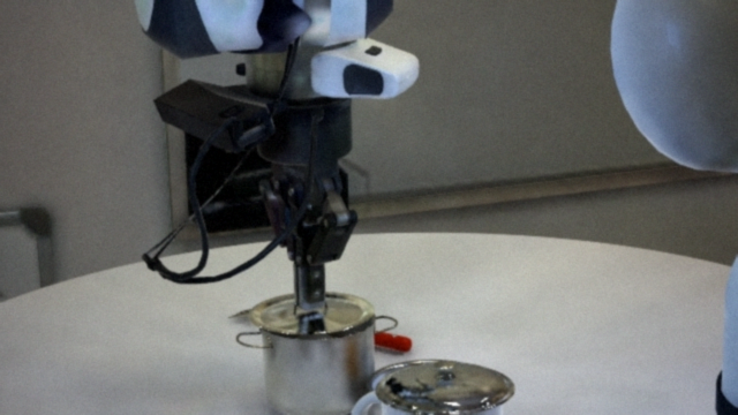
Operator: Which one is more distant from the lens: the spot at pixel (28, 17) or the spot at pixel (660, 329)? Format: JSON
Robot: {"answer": "spot at pixel (28, 17)"}
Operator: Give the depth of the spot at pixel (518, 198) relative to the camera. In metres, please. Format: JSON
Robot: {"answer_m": 2.83}
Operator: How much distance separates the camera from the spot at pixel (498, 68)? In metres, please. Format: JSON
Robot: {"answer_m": 2.77}
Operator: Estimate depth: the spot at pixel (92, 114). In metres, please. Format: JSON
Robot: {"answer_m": 2.62}
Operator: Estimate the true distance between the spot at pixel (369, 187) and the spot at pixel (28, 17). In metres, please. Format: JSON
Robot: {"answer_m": 0.54}
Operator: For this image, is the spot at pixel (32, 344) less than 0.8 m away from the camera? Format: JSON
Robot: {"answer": false}
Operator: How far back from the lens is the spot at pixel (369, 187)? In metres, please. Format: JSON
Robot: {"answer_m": 2.76}
